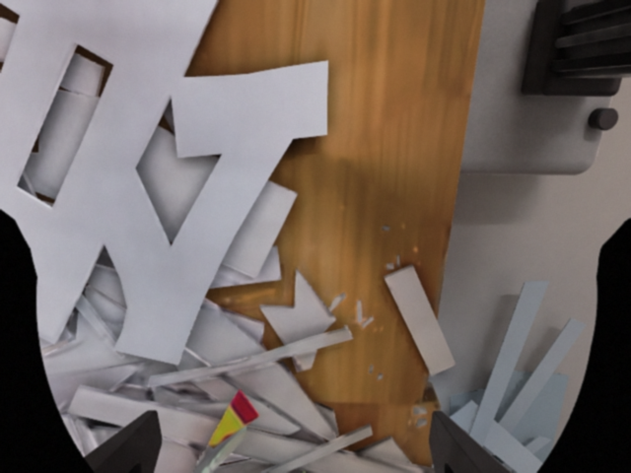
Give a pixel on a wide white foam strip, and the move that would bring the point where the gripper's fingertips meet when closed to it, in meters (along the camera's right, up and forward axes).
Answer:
(428,335), offset (0.086, -0.007, 0.141)

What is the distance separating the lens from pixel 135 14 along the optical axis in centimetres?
19.6

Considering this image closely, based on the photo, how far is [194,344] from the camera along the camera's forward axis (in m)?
0.262

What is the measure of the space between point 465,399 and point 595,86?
38.36 inches

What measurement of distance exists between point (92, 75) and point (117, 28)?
0.101 feet

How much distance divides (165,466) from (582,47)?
743 mm

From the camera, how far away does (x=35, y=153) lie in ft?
0.738

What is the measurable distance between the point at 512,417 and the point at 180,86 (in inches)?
53.05

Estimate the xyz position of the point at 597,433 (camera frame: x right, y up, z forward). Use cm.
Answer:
(1.0, -0.7, 1.4)

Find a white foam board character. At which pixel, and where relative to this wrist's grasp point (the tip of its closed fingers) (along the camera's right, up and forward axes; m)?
(84, 221), offset (-0.129, 0.072, 0.098)

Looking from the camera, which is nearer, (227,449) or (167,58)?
(167,58)

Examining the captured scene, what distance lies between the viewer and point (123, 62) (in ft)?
0.663

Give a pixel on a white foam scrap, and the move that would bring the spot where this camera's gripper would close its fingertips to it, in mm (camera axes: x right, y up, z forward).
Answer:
(290, 326), offset (-11, -1, 141)

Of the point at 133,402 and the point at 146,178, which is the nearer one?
the point at 146,178

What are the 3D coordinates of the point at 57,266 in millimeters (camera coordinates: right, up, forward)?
(-156, -18, 232)

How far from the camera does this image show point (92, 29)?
0.647 feet

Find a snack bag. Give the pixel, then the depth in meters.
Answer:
[242,409], 0.252 meters

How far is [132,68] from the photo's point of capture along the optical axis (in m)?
0.203

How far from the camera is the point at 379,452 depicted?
0.310 m

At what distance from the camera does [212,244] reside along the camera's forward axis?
23.1 cm

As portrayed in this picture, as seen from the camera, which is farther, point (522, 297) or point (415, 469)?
point (522, 297)
